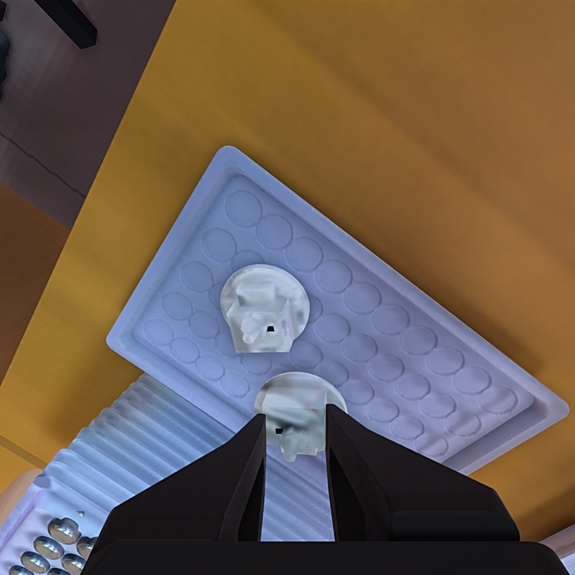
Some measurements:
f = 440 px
The surface at (99, 187) is how far from the camera?
Options: 0.170 meters | 0.079 meters
0.170 meters
For my depth test, please say which of the surface at (572, 516) and the white disc assembly @ (273, 322) is the farther object.
Options: the white disc assembly @ (273, 322) | the surface at (572, 516)
the surface at (572, 516)
camera to the surface at (169, 545) distance pls
Options: 0.065 meters | 0.033 meters | 0.128 meters
0.065 meters
